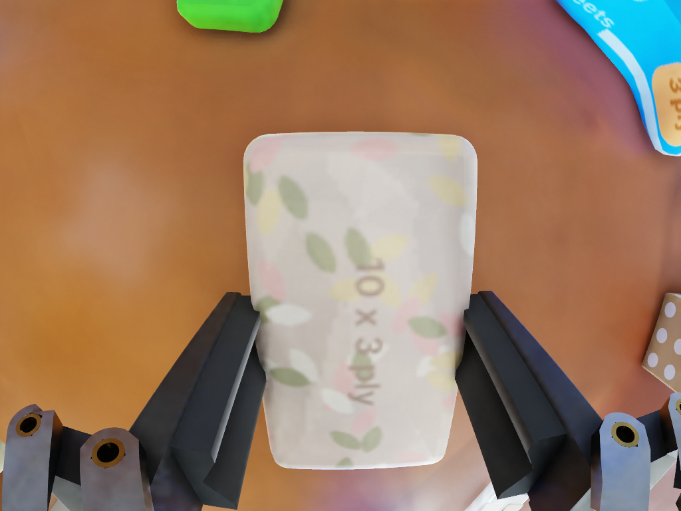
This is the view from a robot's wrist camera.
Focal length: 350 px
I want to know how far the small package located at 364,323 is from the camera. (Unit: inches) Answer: 3.5 in
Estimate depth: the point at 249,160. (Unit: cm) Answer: 8.1 cm
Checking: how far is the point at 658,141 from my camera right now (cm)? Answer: 12.9 cm
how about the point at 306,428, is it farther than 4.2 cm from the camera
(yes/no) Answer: yes
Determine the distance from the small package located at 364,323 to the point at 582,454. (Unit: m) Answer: 0.060 m
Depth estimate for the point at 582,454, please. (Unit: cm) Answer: 4.2 cm
